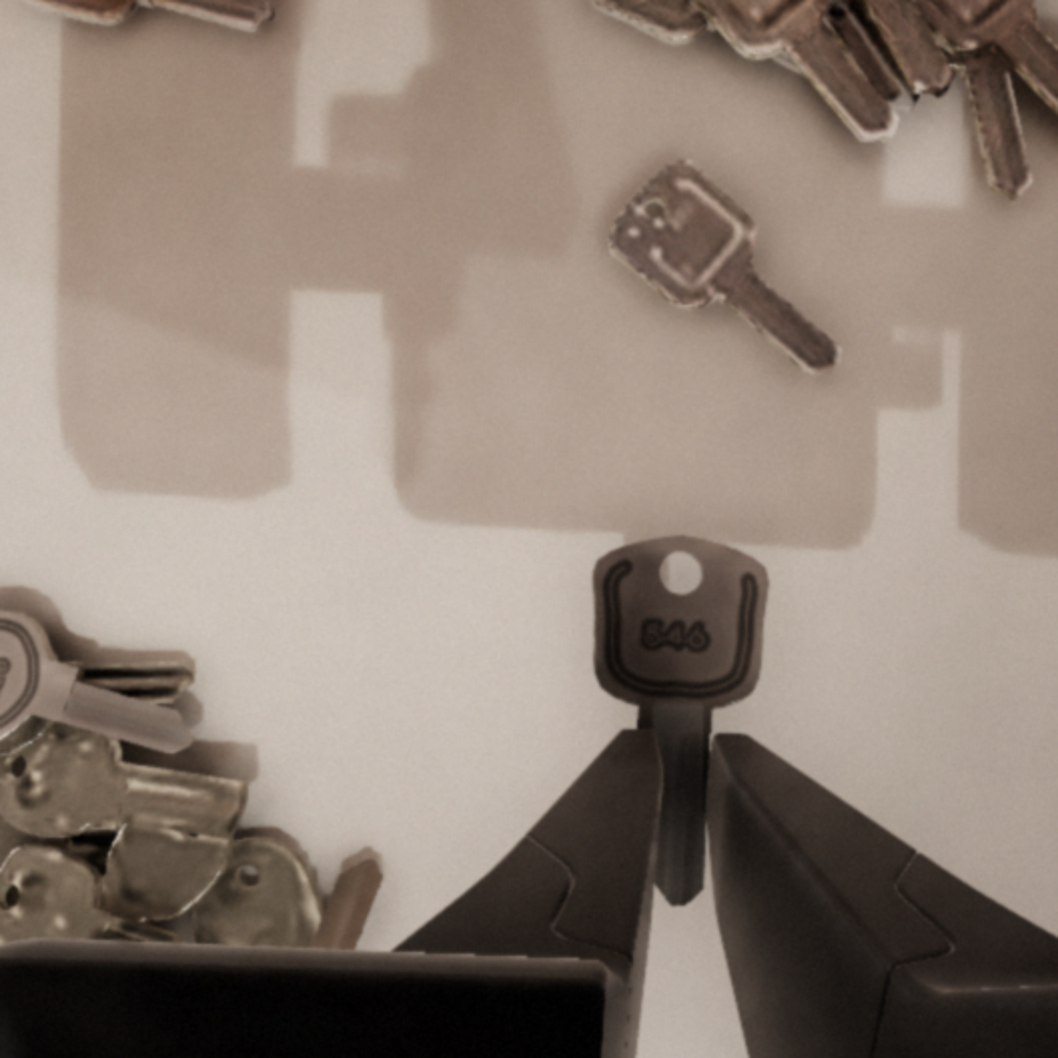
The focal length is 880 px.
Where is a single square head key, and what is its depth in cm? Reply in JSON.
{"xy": [700, 235], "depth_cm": 15.4}
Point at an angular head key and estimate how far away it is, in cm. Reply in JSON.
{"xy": [676, 654], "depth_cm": 11.0}
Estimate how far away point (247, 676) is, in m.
0.156
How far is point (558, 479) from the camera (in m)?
0.156
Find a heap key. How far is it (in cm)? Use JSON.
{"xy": [181, 862], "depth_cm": 15.1}
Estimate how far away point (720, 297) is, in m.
0.154
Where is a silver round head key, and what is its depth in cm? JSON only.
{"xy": [25, 668], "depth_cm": 15.1}
